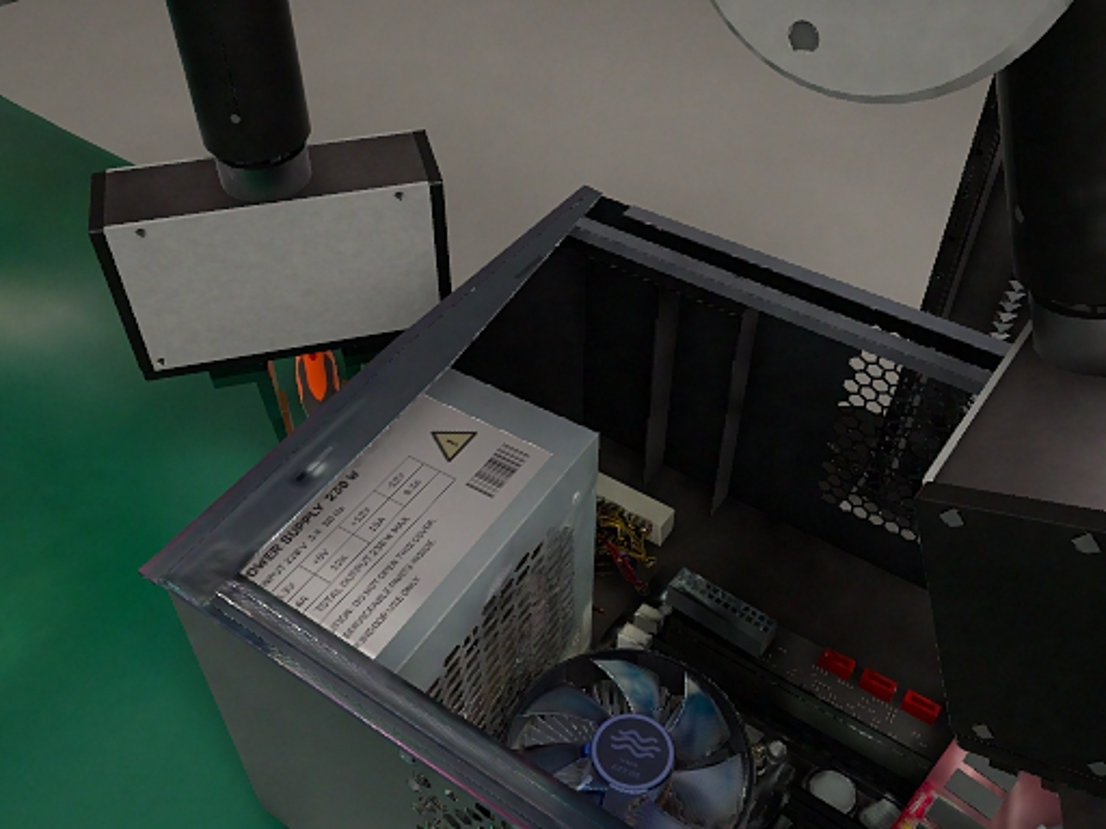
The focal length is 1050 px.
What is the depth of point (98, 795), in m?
0.466
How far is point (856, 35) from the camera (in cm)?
13.9
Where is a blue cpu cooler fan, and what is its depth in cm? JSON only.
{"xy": [688, 763], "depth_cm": 40.3}
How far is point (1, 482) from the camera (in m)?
0.600
